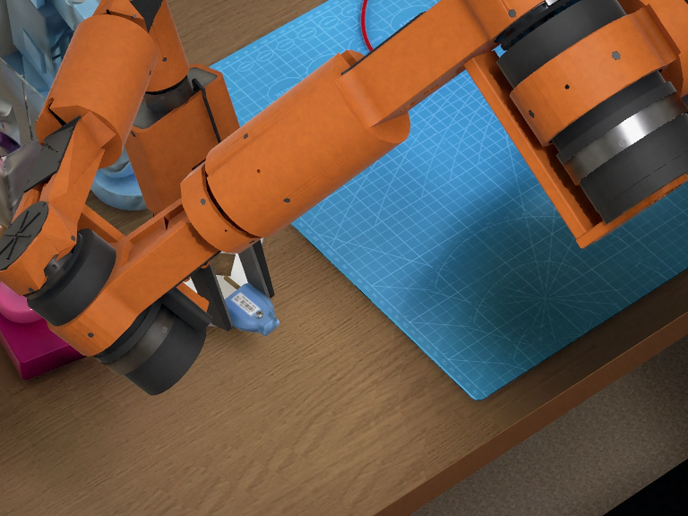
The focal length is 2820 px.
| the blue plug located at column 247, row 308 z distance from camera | 2.19m |
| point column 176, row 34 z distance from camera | 2.05m |
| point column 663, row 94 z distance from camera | 1.60m |
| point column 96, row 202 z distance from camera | 2.40m |
